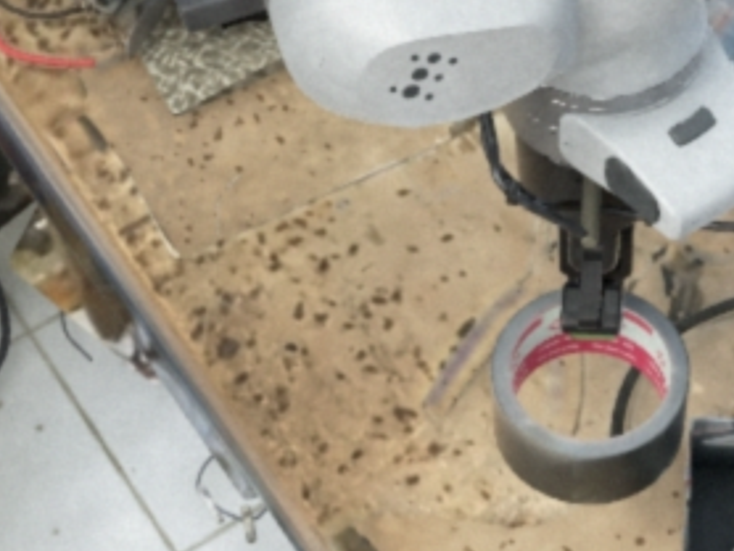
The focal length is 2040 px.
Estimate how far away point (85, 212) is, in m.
1.261
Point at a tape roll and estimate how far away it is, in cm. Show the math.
Position in the image: (645, 325)
Endpoints: (491, 396), (689, 396)
Size in the image = 689 − 491 = 198 px
Physical size ≈ 9.6 cm
Depth = focal length × physical size / size in the image = 2040 × 9.6 / 198 = 98.9 cm
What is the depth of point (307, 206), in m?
1.219
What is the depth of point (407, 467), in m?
1.121
